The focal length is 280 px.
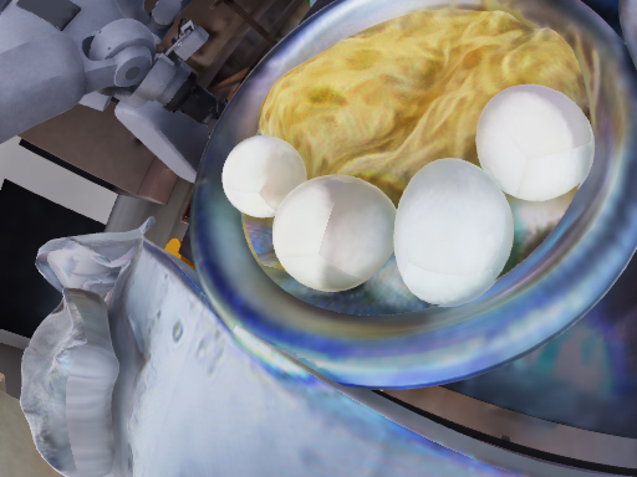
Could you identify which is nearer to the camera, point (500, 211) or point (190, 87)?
point (500, 211)

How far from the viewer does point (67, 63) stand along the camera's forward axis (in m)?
0.169

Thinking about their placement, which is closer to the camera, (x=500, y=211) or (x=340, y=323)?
(x=500, y=211)

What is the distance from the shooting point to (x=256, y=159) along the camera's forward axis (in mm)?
131

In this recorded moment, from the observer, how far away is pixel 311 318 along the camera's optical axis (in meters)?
0.096

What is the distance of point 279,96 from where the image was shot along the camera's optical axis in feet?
0.539

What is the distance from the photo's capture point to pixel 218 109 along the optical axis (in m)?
0.379

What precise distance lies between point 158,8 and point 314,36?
25.32 inches

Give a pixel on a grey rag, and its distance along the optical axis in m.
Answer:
(83, 359), 0.106 m

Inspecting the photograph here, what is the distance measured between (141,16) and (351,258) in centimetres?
94.2

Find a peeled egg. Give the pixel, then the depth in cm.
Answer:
[521, 149], 5.9 cm

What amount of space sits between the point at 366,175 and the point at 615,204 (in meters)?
0.094

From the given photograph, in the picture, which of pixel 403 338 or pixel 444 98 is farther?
pixel 444 98

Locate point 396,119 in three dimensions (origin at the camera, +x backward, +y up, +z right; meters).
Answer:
(-0.134, 0.063, 0.041)

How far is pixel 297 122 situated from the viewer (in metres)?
0.153

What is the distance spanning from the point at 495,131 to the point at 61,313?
27.2 cm

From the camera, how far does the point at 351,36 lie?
0.539 ft

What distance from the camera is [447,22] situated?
12.6cm

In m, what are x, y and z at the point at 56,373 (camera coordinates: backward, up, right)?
(-0.096, -0.078, -0.150)
